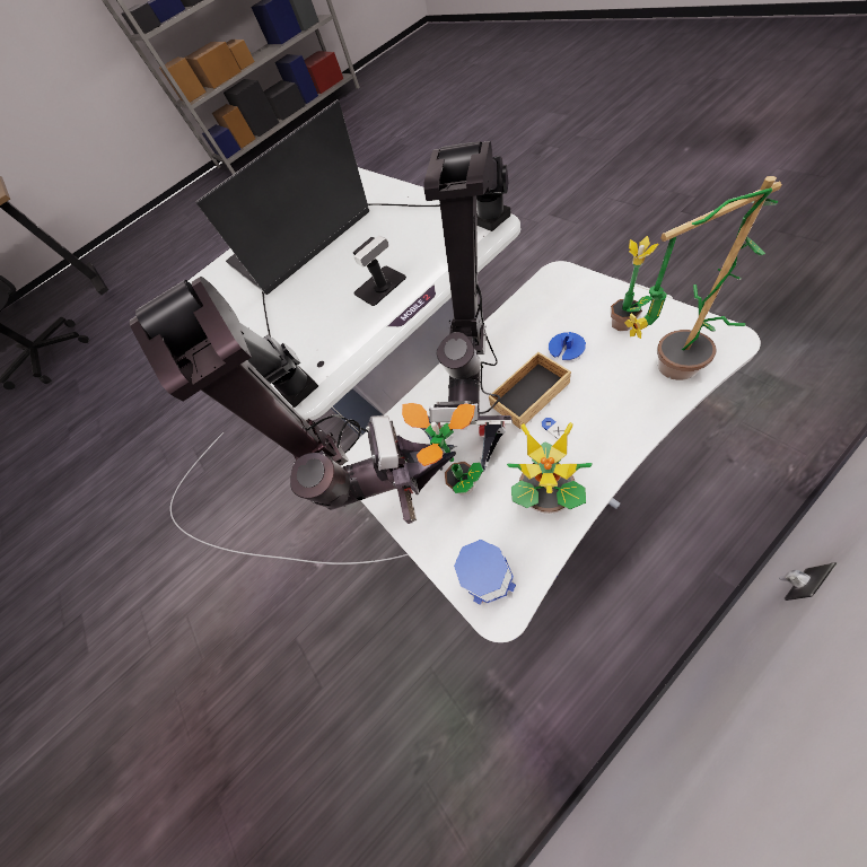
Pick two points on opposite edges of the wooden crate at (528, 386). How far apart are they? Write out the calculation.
True span ≈ 8.8 cm
Edges: (514, 371), (546, 405)
Span in the image = √((546 − 514)² + (405 − 371)²) = 47 px
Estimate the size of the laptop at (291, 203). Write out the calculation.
True span ≈ 37.9 cm
Edges: (230, 248), (355, 158)
Span in the image = √((355 − 230)² + (248 − 158)²) = 154 px
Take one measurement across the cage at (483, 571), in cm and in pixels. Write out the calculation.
True span ≈ 6.9 cm
Edges: (459, 581), (507, 562)
Span in the image = √((507 − 459)² + (581 − 562)²) = 52 px
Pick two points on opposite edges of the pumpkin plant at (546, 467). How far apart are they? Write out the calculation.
True span ≈ 9.0 cm
Edges: (518, 468), (591, 467)
Span in the image = √((591 − 518)² + (468 − 467)²) = 73 px
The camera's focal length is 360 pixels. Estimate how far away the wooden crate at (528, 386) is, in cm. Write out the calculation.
Depth = focal length × true span / span in the image = 360 × 8.8 / 47 = 67.4 cm
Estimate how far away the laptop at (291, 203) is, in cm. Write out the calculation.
Depth = focal length × true span / span in the image = 360 × 37.9 / 154 = 88.6 cm
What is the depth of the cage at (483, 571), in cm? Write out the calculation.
Depth = focal length × true span / span in the image = 360 × 6.9 / 52 = 47.8 cm
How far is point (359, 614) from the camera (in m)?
1.243
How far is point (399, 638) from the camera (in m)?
1.176
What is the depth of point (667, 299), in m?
0.741
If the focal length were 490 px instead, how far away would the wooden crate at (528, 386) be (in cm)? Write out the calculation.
Depth = focal length × true span / span in the image = 490 × 8.8 / 47 = 91.7 cm
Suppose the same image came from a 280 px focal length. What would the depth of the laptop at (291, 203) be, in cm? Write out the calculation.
Depth = focal length × true span / span in the image = 280 × 37.9 / 154 = 68.9 cm
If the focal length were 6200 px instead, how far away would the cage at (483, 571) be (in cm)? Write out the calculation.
Depth = focal length × true span / span in the image = 6200 × 6.9 / 52 = 822.7 cm
